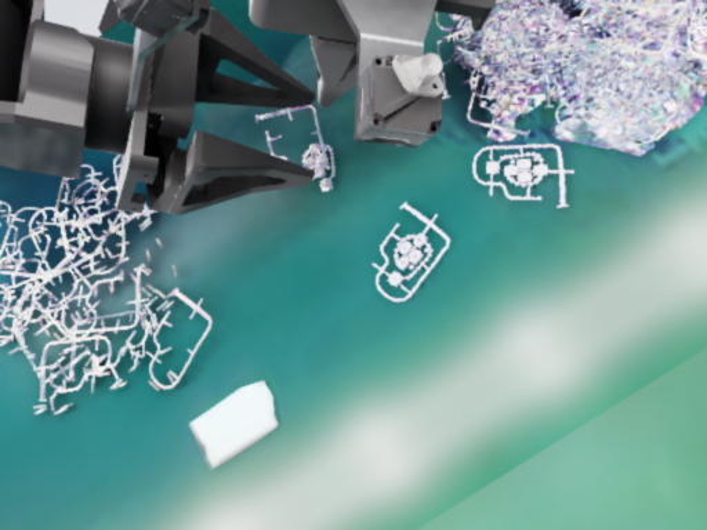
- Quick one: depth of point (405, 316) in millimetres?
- 376 mm
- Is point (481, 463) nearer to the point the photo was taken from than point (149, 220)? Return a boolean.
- true
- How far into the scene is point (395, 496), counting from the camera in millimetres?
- 348 mm
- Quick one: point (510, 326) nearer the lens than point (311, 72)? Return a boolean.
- true
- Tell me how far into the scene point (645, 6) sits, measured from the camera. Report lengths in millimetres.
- 374 mm
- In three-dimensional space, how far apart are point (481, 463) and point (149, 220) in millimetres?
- 262 mm
